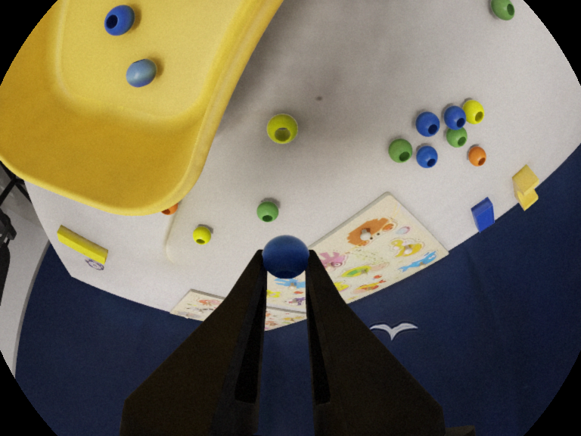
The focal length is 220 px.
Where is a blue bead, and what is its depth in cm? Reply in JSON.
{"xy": [281, 264], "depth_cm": 7.8}
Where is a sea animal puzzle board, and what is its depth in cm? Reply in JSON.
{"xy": [379, 253], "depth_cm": 26.5}
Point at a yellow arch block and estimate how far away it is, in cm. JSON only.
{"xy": [523, 182], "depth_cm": 15.4}
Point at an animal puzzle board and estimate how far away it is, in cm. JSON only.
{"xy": [181, 303], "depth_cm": 39.8}
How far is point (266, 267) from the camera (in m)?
0.082
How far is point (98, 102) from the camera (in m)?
0.096
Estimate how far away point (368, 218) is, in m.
0.207
